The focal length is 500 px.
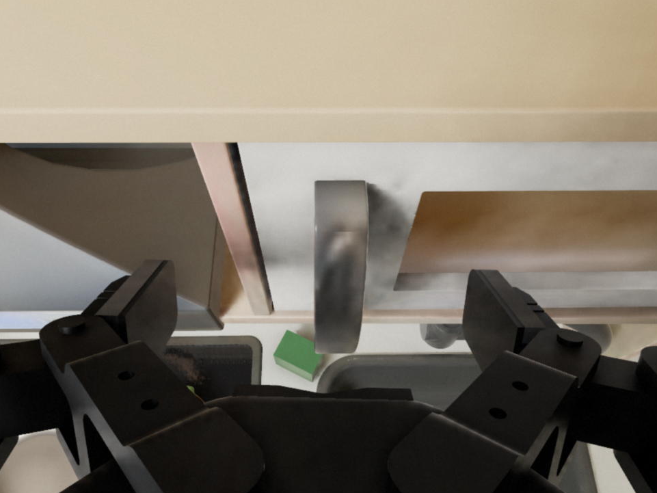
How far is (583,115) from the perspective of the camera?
0.339 feet

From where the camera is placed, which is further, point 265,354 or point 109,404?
point 265,354

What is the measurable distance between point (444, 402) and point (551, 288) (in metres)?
0.352

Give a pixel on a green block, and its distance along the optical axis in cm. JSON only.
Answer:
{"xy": [296, 356], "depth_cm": 44.5}

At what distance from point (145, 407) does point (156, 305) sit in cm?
6.0

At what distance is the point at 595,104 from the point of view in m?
0.103

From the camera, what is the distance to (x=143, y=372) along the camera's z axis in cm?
7.8

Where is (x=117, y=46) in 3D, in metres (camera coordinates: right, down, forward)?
(-0.045, -0.043, 0.107)

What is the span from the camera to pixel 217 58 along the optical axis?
0.349ft

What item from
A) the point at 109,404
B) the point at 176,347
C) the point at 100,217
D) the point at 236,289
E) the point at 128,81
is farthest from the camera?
the point at 176,347

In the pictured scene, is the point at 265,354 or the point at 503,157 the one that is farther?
the point at 265,354

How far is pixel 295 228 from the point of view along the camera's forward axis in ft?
0.502

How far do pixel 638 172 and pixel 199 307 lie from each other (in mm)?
158

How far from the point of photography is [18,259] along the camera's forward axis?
0.194 metres

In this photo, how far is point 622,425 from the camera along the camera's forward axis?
0.099 meters

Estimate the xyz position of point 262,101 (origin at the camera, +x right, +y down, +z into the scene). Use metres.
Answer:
(-0.013, -0.029, 0.101)

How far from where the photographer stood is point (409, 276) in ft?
0.677

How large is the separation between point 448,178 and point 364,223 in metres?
0.026
